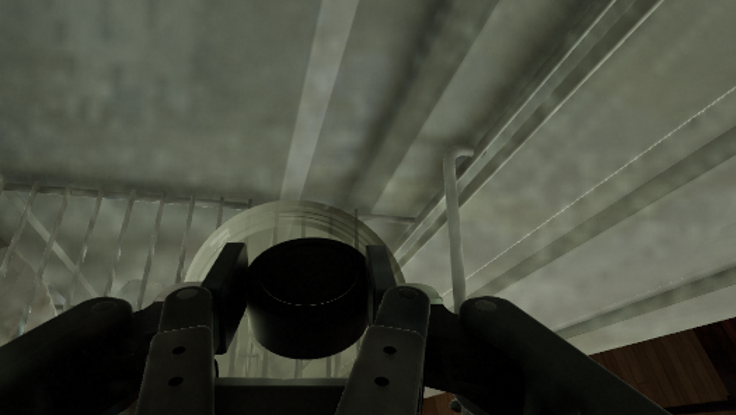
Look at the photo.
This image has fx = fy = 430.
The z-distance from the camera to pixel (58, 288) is 33.2 cm.
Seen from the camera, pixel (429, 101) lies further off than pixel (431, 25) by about 2.1 cm.
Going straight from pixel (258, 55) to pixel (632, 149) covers 15.9 cm.
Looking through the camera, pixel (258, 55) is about 13.6 cm away.
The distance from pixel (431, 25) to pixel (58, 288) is 35.4 cm.
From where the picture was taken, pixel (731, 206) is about 25.3 cm away.
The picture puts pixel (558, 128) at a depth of 17.6 cm.
